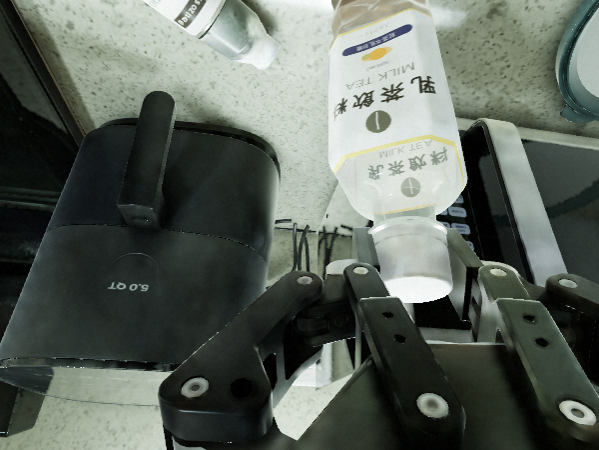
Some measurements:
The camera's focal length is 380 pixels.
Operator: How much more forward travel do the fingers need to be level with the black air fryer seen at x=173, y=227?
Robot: 208 mm
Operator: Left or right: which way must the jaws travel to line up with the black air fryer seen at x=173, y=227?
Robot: left
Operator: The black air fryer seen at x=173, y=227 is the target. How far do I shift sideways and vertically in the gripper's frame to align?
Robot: left: 200 mm, then down: 82 mm
